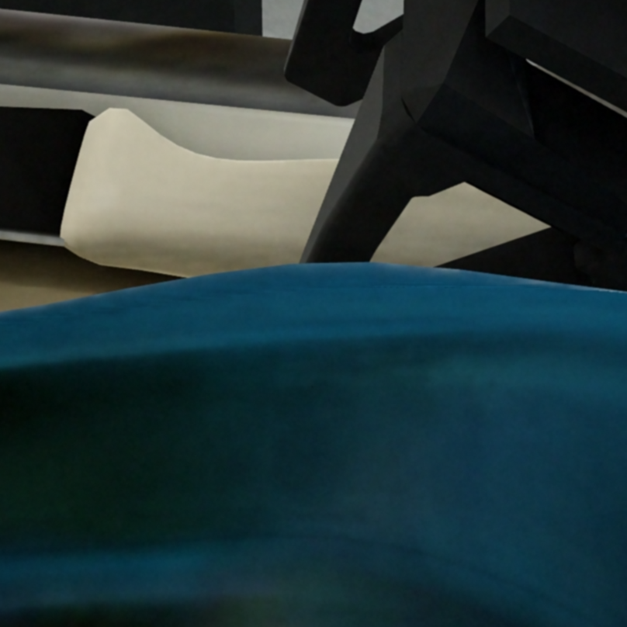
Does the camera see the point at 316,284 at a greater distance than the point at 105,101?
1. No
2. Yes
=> 1
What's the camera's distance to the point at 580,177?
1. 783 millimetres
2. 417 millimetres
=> 2
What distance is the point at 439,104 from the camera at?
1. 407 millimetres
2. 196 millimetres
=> 1
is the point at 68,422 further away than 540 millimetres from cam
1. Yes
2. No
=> 2
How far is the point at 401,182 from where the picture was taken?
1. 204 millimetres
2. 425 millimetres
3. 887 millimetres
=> 2
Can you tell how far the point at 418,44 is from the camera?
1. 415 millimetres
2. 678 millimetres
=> 1
